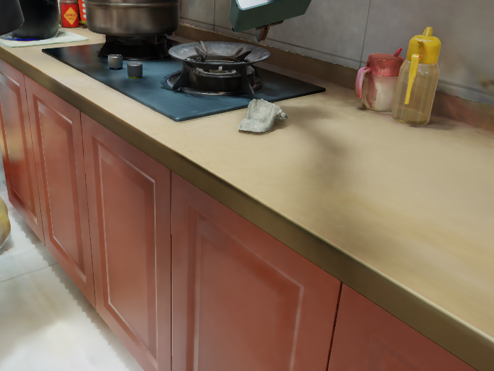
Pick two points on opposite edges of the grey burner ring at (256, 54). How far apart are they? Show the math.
Actual size ≈ 23.7 cm
Edge pixels: (170, 55), (270, 55)
Size in the image = 270 − 170 = 100 px
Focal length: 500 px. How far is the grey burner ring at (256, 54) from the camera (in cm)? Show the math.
Distance = focal length × actual size ÷ size in the image = 500 × 23.7 ÷ 100 = 118.5 cm
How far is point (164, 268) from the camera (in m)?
1.066
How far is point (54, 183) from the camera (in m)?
1.534
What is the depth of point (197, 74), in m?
1.181
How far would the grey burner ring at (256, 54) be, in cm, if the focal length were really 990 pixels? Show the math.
Distance = focal length × actual size ÷ size in the image = 990 × 23.7 ÷ 100 = 234.6 cm
